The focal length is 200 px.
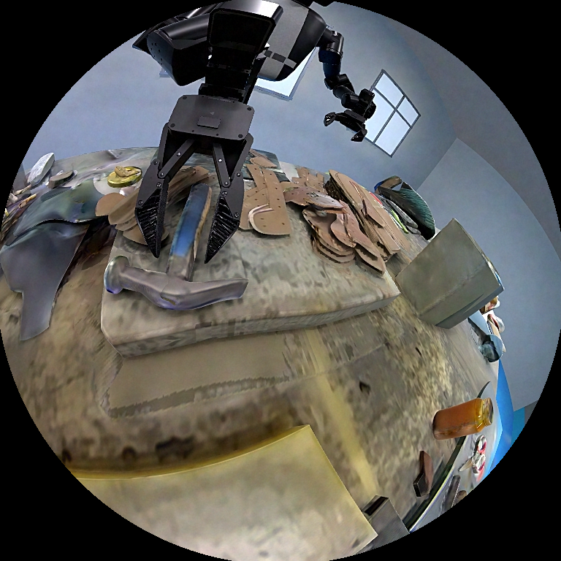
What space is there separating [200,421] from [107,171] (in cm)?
52.9

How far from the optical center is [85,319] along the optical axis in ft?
0.475

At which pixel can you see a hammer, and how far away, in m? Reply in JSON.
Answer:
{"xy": [166, 296], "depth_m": 0.141}

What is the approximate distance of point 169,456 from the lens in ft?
0.367

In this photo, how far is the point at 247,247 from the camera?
24.8 centimetres

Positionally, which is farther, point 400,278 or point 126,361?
point 400,278

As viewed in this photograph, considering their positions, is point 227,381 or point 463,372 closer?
point 227,381

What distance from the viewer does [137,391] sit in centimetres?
13.8

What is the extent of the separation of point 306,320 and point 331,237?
0.151m

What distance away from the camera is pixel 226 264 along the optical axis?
21.9cm

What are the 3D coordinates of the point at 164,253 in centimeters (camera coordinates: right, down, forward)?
(-13.1, -3.1, 19.4)

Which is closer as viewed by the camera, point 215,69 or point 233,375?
point 215,69

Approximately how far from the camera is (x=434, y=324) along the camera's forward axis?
1.354 ft

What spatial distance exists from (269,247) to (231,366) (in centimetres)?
15.9

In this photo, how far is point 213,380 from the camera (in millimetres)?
179

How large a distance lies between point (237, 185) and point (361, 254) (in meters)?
0.232

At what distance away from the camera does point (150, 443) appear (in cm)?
11.2

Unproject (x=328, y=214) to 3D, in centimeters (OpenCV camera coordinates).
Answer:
(9.5, -13.1, 36.7)

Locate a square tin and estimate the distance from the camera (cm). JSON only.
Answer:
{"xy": [451, 256], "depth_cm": 30.6}
